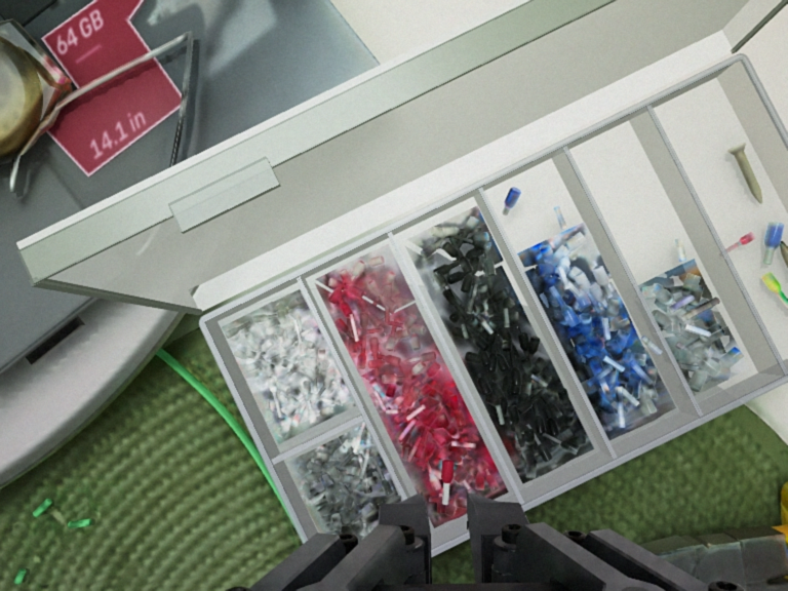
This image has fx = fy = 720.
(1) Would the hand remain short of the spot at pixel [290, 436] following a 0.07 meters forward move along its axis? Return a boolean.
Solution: False
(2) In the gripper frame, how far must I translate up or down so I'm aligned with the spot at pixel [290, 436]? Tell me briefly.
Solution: It's 0.011 meters up.
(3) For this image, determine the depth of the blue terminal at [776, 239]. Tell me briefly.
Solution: Roughly 0.266 meters.
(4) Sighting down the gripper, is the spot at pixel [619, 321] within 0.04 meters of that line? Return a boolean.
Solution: False
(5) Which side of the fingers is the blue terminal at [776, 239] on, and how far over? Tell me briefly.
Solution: Around 0.125 meters right.
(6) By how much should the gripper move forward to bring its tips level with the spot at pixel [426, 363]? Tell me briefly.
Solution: Looks like 0.035 meters.
